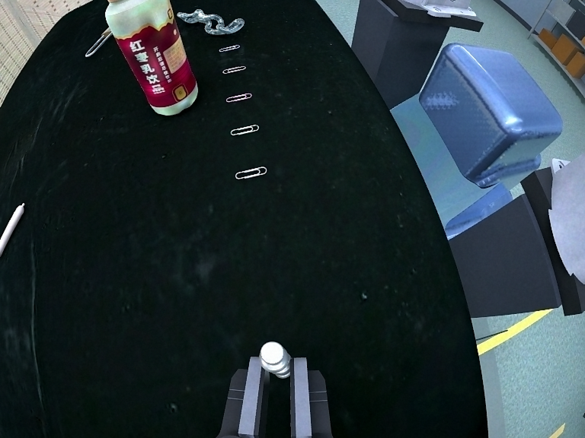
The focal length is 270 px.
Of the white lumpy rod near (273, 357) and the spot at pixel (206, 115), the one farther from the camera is the spot at pixel (206, 115).
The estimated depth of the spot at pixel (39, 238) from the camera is 21 cm.
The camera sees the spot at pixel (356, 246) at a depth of 21 cm.
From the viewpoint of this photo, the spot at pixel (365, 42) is 49 cm away.
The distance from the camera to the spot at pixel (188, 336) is 18 cm.
